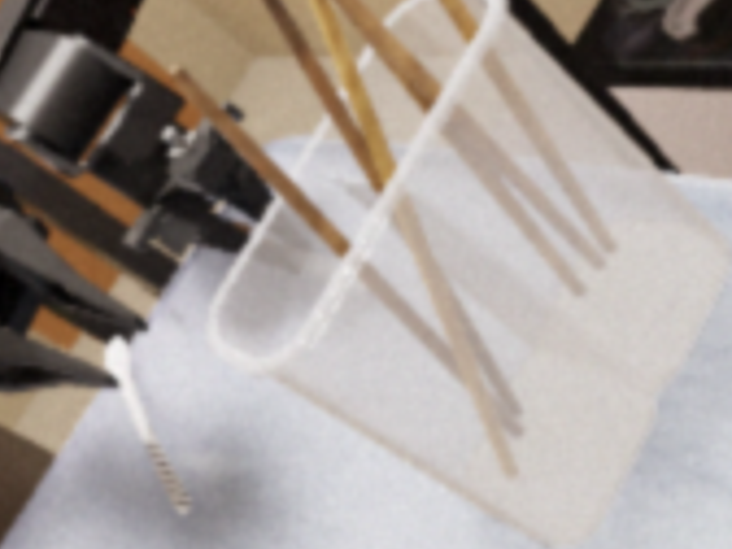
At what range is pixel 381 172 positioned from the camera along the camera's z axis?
0.960ft

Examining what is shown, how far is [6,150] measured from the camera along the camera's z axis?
933 millimetres

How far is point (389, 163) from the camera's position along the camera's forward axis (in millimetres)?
290

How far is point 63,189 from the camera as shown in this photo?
98.6 cm

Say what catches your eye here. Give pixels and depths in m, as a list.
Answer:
- white long spoon [180, 494]: 0.514 m
- tan wooden chopstick [320, 10]: 0.254 m

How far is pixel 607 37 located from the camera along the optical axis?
1034mm

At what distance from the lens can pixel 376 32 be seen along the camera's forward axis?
268 millimetres

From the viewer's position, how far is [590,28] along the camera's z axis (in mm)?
1059
